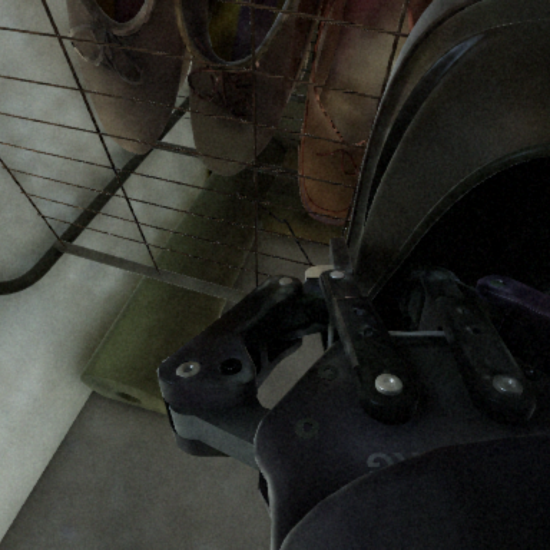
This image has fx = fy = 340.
### For alignment with the surface at [115, 334], how should the TCP move across and up or down in its own frame? Use centimeters. Answer in a sentence.
Translate 29.1 cm left and 22.4 cm down.

### Estimate the vertical offset, in the tool frame, from the end-effector axis to the surface at [82, 138]. Use centimeters. Answer in a sentence.
I'd say 2.6 cm up.

### Along the approach direction, how far must the gripper still advance to reach the shoe rack at [56, 249]? Use centimeters. Tell me briefly.
Around 17.7 cm to go.

### Is the target, the shoe rack at [56, 249], left or right of where the fingers are? Answer in a sentence.
I'd say left.

### Tell me how far the end effector's fingertips are from the surface at [122, 93]. Use centimeters. Answer in a sentence.
The surface at [122, 93] is 31.7 cm away.

